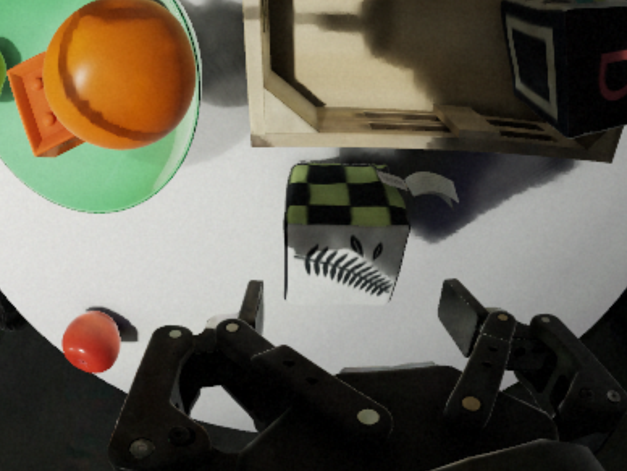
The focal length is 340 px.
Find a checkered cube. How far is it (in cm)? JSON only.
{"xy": [364, 227], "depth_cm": 19.5}
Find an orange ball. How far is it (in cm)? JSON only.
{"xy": [91, 88], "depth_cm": 10.7}
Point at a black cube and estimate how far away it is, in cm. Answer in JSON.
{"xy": [571, 63], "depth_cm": 12.7}
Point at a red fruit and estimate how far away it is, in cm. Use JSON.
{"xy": [81, 345], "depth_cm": 32.9}
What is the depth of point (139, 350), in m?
0.43
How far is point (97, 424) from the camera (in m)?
0.90
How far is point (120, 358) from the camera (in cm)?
45.7
